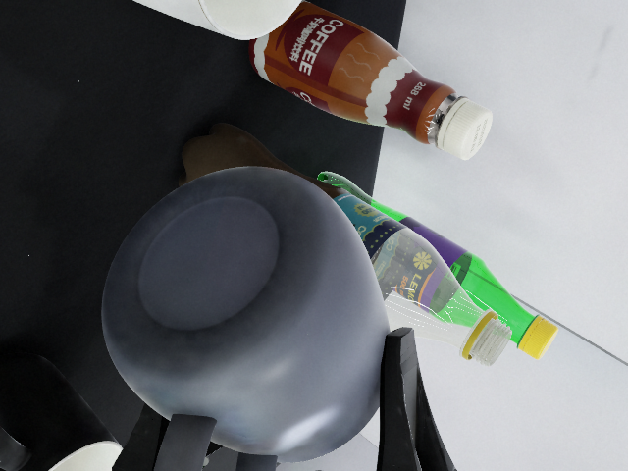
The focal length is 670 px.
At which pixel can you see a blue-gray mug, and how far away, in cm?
(228, 296), 20.4 cm

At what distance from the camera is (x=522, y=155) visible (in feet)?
1.927

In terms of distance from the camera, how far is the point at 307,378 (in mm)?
200

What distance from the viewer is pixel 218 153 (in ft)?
1.434

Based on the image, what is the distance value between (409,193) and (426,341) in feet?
0.651

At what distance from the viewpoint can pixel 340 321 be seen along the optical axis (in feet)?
0.663

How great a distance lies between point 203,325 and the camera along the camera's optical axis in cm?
20.1

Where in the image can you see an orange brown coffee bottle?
[349,77]

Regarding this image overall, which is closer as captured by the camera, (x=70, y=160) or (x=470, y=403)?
(x=70, y=160)

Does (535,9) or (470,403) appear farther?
(470,403)

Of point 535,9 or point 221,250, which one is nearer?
point 221,250

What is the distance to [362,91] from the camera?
16.21 inches

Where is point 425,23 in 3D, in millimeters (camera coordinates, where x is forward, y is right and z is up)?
(588, 97, 185)

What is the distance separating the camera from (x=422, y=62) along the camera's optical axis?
0.610 metres

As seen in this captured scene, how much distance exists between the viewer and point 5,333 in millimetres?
417

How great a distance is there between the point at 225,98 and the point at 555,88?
265 millimetres

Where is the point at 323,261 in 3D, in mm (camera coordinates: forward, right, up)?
(201, 3, -8)

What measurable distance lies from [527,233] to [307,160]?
0.706ft

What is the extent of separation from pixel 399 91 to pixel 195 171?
141 millimetres
